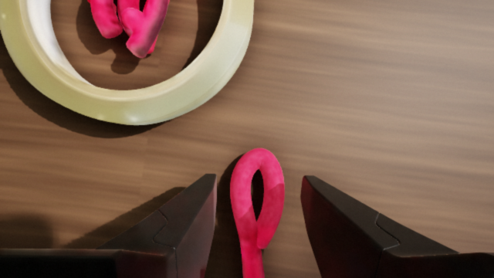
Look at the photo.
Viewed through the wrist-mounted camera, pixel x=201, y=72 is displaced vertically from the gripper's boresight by 4.0 cm up.
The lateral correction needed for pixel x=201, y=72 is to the left.
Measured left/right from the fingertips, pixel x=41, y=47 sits 8.2 cm left.
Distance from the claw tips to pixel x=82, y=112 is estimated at 7.2 cm.
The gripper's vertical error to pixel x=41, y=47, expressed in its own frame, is 5.0 cm up.
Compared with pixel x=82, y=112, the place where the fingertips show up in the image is lower.
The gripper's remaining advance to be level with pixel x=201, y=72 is 1.8 cm.
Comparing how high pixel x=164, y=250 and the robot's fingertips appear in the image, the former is lower.
